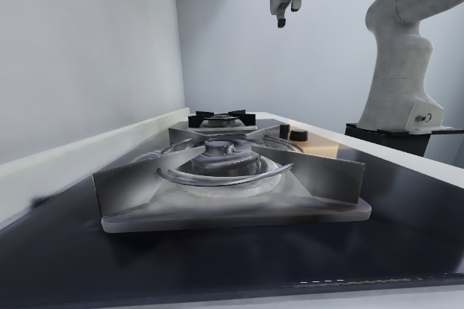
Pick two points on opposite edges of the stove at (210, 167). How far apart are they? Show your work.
Real size ≈ 20.0 cm
Edge pixels: (91, 174), (349, 161)
Size in pixels = √((349 − 91)² + (174 − 161)²) = 258 px
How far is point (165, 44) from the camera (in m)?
0.808
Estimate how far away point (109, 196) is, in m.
0.133
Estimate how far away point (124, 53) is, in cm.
43.8
